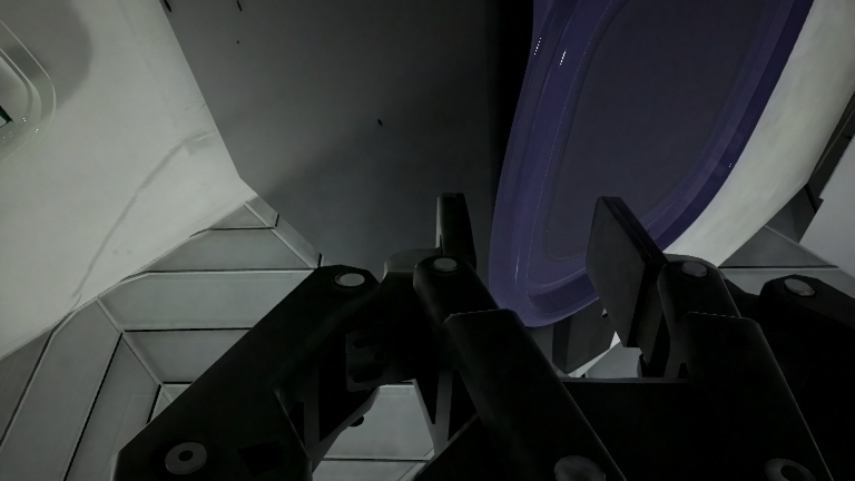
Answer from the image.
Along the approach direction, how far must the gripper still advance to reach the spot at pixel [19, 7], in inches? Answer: roughly 10.8 in
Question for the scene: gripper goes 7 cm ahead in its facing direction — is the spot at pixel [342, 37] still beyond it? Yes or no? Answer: yes
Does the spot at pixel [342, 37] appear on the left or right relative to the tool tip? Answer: left
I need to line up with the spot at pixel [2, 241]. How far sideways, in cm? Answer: 31.9 cm left
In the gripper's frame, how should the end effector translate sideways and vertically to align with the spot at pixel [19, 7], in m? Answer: 0.261 m left / 0.018 m up
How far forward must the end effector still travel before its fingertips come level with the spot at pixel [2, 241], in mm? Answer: roughly 277 mm
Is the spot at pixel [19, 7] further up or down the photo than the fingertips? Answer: up
